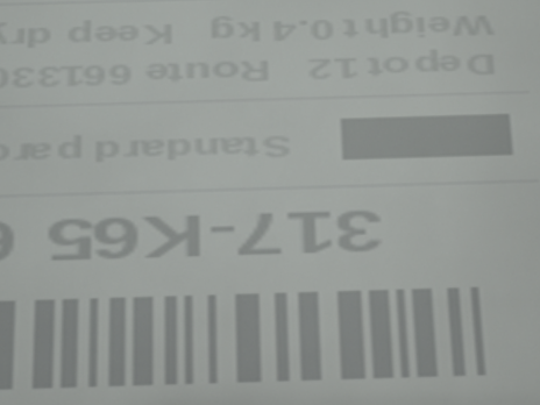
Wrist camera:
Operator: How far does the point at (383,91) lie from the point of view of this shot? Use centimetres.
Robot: Approx. 8.0 centimeters
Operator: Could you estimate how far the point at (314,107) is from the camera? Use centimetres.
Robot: Approx. 8.0 centimeters
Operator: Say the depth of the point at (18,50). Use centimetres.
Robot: Approx. 8.1 centimeters
